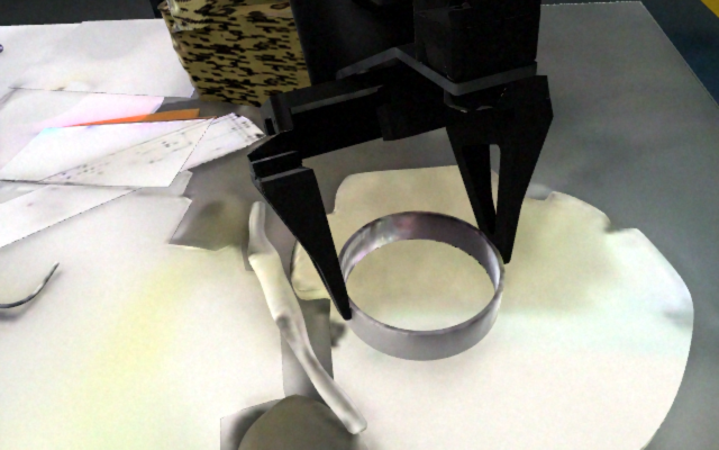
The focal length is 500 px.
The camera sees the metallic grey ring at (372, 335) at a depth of 22.6 centimetres.
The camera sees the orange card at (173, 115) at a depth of 47.6 centimetres.
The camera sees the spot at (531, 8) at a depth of 12.4 centimetres.
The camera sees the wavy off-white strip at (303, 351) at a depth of 25.3 centimetres.
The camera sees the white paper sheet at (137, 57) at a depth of 59.2 centimetres.
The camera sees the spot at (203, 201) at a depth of 37.5 centimetres.
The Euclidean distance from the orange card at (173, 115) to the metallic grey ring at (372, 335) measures 34.6 centimetres.
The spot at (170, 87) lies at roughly 52.4 centimetres from the camera.
